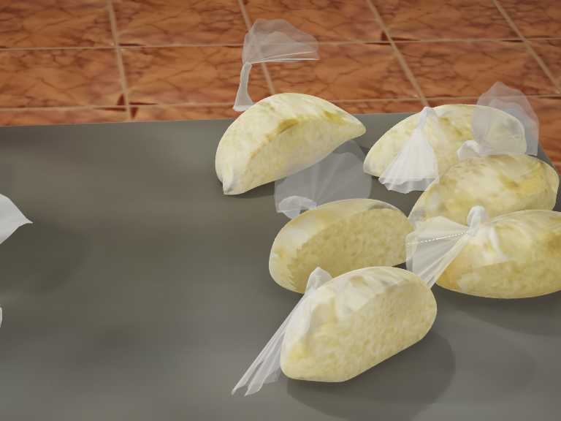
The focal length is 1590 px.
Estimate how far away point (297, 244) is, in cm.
121.1
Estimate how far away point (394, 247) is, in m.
1.269
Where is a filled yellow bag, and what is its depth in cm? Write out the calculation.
Location: (390, 310)
Opposite edges: (322, 269), (338, 382)
Span in pixels = √((338 − 322)² + (382 − 269)²) = 114 px
True span ≈ 8.1 cm
Distance from the camera = focal length × true span ÷ span in pixels = 1590 × 8.1 ÷ 114 = 113.0 cm
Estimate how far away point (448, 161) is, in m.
1.402
